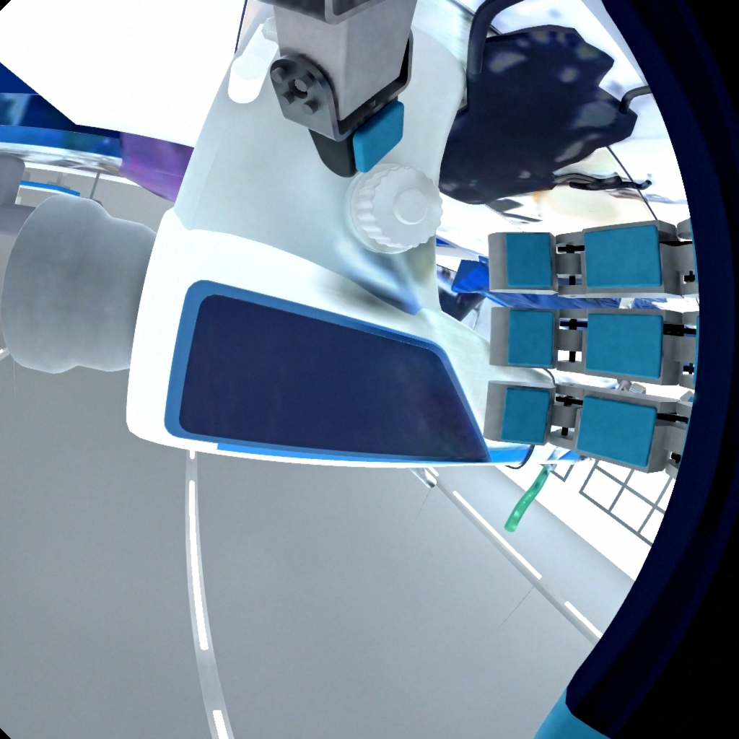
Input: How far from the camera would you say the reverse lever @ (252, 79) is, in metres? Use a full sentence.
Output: In camera coordinates, the reverse lever @ (252, 79) has a depth of 0.081 metres.
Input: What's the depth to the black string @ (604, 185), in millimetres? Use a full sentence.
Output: From the viewpoint of this photo, the black string @ (604, 185) is 166 millimetres away.
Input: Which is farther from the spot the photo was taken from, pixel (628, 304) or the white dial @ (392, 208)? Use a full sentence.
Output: Comparing how far pixel (628, 304) and the white dial @ (392, 208) are from the camera, the farther is pixel (628, 304).
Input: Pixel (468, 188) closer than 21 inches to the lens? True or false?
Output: true
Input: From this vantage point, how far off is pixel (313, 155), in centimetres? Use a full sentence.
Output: The z-distance from the camera to pixel (313, 155) is 11.7 centimetres.
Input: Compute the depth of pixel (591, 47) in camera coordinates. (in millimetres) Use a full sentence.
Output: The estimated depth of pixel (591, 47) from the camera is 72 millimetres.
